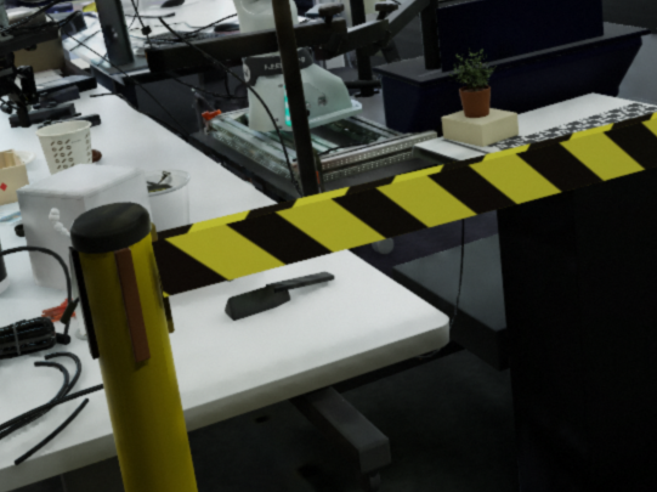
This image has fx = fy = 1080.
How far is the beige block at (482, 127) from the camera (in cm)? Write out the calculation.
Real span ≈ 12.9 cm
Edge pixels: (443, 131), (518, 124)
Span in pixels = sqrt((518 - 443)^2 + (131 - 124)^2) = 75 px
Depth = focal length * real span / span in pixels = 1080 * 12.9 / 75 = 185.8 cm
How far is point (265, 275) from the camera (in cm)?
137.6
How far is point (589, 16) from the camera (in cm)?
200.9
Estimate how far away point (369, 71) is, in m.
2.42
